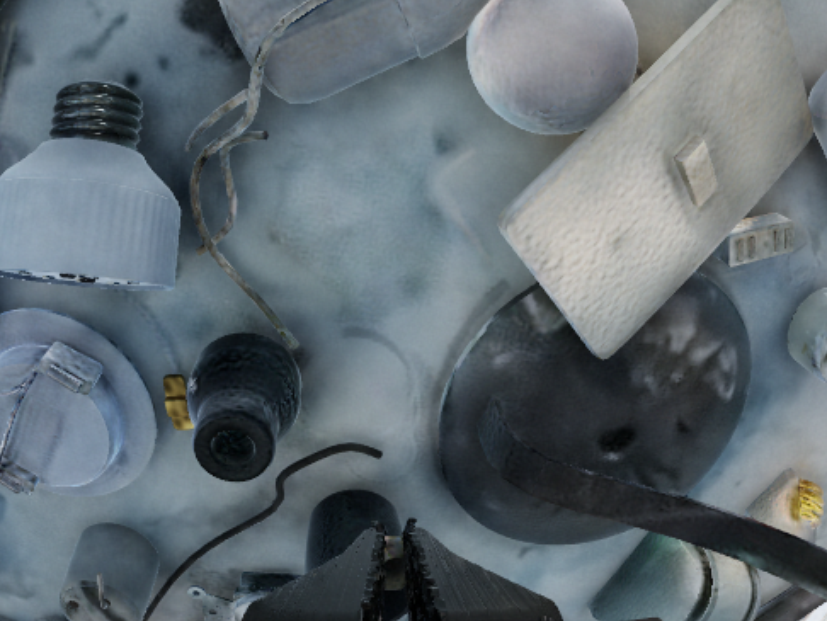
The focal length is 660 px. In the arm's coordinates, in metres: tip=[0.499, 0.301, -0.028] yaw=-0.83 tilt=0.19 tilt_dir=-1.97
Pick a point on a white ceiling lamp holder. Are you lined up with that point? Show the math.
White ceiling lamp holder: at (24, 400)
Spot straight below the gripper: (379, 427)
Offset right in the image ≈ -0.122 m
Offset up in the image ≈ 0.021 m
Image right, in the arm's axes = (cos(yaw), sin(yaw)) = (cos(-0.83), sin(-0.83)) = (0.675, -0.738)
Image up, in the arm's axes = (-sin(yaw), cos(yaw)) = (0.738, 0.675)
Move = offset right * image right + offset up * image up = -0.122 * (0.675, -0.738) + 0.021 * (0.738, 0.675) = (-0.067, 0.104) m
Goal = tip + move = (0.499, 0.301) + (-0.067, 0.104) = (0.432, 0.405) m
Length of the move = sqrt((-0.067)^2 + 0.104^2) = 0.124 m
Lined up (within 0.02 m)? 0.124 >= 0.02, so no
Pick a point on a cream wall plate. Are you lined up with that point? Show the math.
Cream wall plate: at (591, 250)
Spot straight below the gripper: (379, 427)
Offset right in the image ≈ 0.055 m
Offset up in the image ≈ 0.077 m
Image right, in the arm's axes = (cos(yaw), sin(yaw)) = (cos(-0.83), sin(-0.83)) = (0.675, -0.738)
Image up, in the arm's axes = (-sin(yaw), cos(yaw)) = (0.738, 0.675)
Move = offset right * image right + offset up * image up = 0.055 * (0.675, -0.738) + 0.077 * (0.738, 0.675) = (0.094, 0.011) m
Goal = tip + move = (0.499, 0.301) + (0.094, 0.011) = (0.593, 0.312) m
Length of the move = sqrt(0.094^2 + 0.011^2) = 0.095 m
Lined up (within 0.02 m)? 0.095 >= 0.02, so no
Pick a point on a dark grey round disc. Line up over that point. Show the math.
Dark grey round disc: at (587, 426)
Spot straight below the gripper: (379, 427)
Offset right in the image ≈ 0.073 m
Offset up in the image ≈ 0.003 m
Image right, in the arm's axes = (cos(yaw), sin(yaw)) = (cos(-0.83), sin(-0.83)) = (0.675, -0.738)
Image up, in the arm's axes = (-sin(yaw), cos(yaw)) = (0.738, 0.675)
Move = offset right * image right + offset up * image up = 0.073 * (0.675, -0.738) + 0.003 * (0.738, 0.675) = (0.051, -0.052) m
Goal = tip + move = (0.499, 0.301) + (0.051, -0.052) = (0.550, 0.249) m
Length of the move = sqrt(0.051^2 + (-0.052)^2) = 0.073 m
Already lined up (within 0.02 m)? 0.073 >= 0.02, so no
